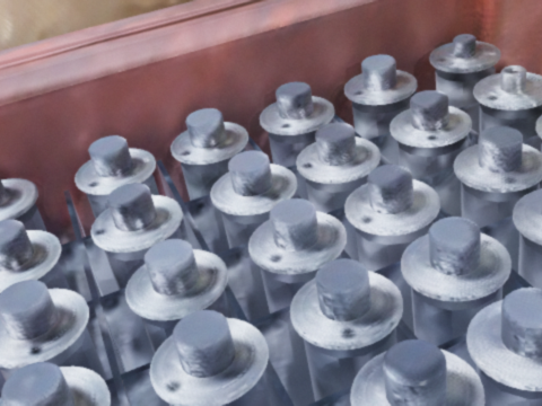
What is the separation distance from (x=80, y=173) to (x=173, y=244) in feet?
0.285

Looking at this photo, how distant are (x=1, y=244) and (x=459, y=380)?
152 mm

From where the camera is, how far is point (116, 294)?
25.0 cm

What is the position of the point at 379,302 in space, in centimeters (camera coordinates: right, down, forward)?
(3.1, 2.9, 20.6)

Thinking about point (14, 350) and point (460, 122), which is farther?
point (460, 122)

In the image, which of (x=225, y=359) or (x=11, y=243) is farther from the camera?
(x=11, y=243)

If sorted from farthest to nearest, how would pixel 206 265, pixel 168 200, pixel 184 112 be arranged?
pixel 184 112
pixel 168 200
pixel 206 265

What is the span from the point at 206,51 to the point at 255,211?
9.3 cm

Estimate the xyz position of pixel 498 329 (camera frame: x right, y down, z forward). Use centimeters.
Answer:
(6.0, 3.4, 19.0)

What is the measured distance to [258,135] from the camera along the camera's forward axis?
0.344 metres

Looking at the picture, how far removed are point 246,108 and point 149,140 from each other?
0.154 ft

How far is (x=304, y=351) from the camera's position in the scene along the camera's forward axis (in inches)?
9.47

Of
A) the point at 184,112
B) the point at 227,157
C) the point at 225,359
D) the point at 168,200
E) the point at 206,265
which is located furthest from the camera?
the point at 184,112

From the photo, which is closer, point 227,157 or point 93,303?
point 93,303

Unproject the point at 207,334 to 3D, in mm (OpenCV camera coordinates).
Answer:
(-17, 35, 191)

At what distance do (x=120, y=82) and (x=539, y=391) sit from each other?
20.8 cm

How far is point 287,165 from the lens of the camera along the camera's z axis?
31.4cm

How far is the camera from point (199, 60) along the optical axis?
12.48 inches

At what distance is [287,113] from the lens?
0.306m

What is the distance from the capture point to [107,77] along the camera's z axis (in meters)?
0.305

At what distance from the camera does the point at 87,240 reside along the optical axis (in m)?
0.281

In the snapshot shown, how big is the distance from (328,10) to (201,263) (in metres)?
0.150

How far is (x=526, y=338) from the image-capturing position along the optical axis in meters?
0.177
